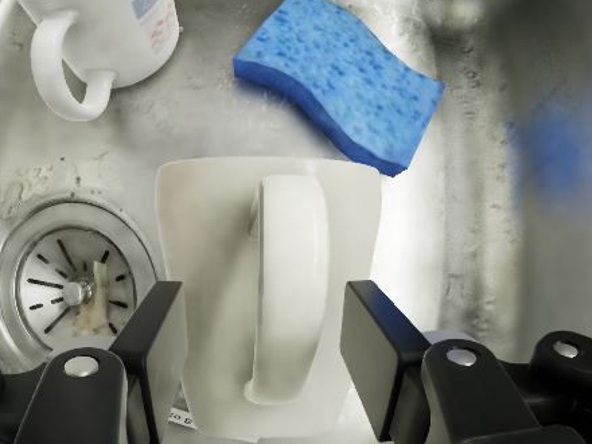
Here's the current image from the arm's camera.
1. Does the spot at pixel 306,276 fall at a range of less than 160 mm from the camera?
Yes.
2. I'd like the distance from the camera to the blue sponge @ 386,133.
The depth is 186 mm.
3. Quick one: depth of the spot at pixel 209,67?
Its depth is about 200 mm.
4. Tell me: the spot at pixel 563,46 or the spot at pixel 206,365, which is nearer the camera?
The spot at pixel 206,365 is nearer.
5. Camera distance of the spot at pixel 415,32?
It's about 229 mm away.
6. Of the spot at pixel 331,49 and the spot at pixel 580,289, which has the smaller depth?
Pretty sure it's the spot at pixel 580,289.
7. Compute the norm of the vector from the blue sponge @ 386,133 to the spot at pixel 563,46.
My estimate is 125 mm.
